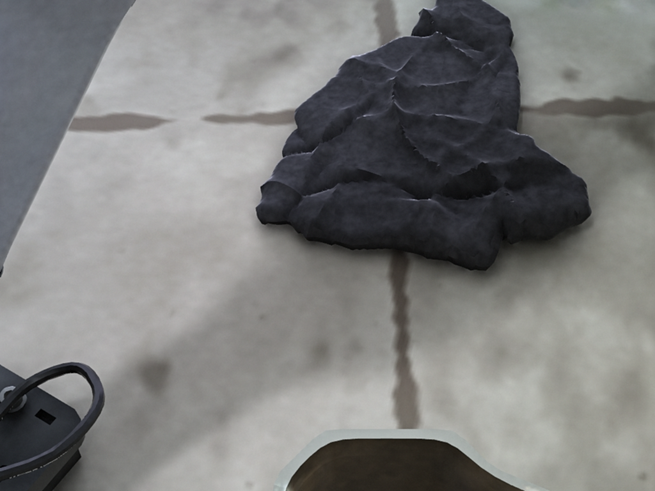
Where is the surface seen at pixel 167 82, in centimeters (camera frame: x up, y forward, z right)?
(9.2, 72.7, -9.1)

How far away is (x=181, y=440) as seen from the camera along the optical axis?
580 millimetres

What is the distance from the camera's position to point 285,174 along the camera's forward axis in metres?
0.667

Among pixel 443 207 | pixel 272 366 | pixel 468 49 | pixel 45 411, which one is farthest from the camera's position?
pixel 468 49

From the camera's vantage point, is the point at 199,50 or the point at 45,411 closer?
the point at 45,411

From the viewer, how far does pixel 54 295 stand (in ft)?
2.083

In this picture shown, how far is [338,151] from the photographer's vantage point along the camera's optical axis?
67.6cm

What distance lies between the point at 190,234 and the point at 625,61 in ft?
0.874

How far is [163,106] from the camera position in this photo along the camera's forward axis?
715 millimetres

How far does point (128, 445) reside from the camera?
58.0cm

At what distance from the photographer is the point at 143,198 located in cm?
67.3

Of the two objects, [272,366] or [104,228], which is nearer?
[272,366]

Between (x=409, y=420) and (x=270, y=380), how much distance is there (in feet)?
0.223

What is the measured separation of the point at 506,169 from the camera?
25.63 inches

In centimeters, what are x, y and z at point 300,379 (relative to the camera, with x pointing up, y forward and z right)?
(-6.2, 59.8, -1.2)

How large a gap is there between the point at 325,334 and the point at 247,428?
0.205ft

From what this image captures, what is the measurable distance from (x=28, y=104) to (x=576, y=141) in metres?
0.383

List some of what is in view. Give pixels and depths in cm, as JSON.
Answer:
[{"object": "dark grey cloth", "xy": [424, 137], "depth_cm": 67.2}]
